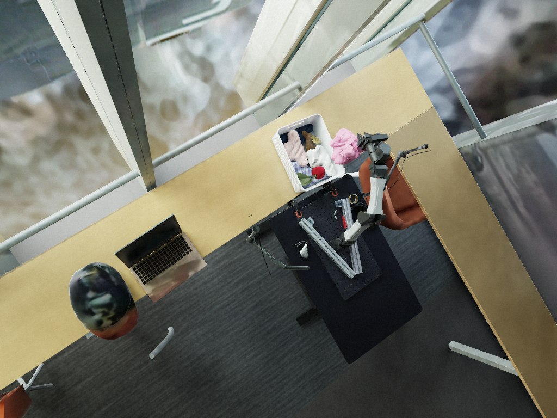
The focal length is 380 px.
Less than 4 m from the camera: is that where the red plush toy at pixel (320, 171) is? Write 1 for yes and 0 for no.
1

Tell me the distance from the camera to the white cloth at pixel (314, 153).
Roughly 2.24 m.

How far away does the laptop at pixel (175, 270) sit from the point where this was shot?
Estimated at 2.04 m.

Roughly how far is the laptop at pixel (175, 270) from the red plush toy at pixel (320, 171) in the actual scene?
I get 0.97 m.

